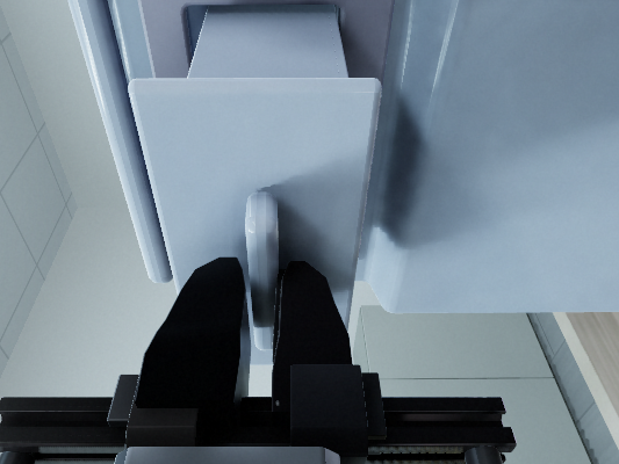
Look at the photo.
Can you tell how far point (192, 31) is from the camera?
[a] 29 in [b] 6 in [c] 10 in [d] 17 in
b

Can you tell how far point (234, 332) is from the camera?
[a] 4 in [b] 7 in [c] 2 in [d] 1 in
a

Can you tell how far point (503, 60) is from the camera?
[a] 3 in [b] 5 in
b

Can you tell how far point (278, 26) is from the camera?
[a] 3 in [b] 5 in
b

